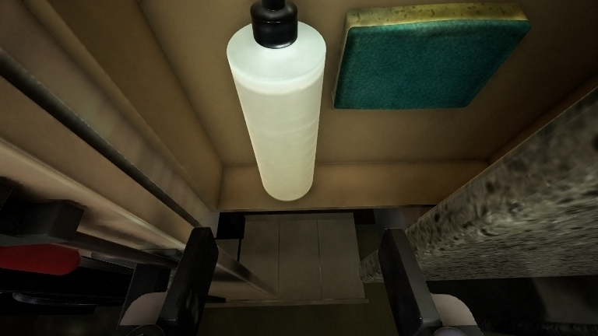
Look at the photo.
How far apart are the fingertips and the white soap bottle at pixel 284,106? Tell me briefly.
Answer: Close to 7.6 centimeters.
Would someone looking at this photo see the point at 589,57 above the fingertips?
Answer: Yes.
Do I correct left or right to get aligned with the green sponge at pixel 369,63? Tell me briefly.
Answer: Right, no doubt.
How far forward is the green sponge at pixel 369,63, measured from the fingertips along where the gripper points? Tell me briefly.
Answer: Around 11.0 centimeters forward.
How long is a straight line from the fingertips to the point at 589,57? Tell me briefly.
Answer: Roughly 27.7 centimeters.
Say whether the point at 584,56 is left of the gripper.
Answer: No
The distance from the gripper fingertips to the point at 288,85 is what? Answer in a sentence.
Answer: I estimate 7.9 centimeters.
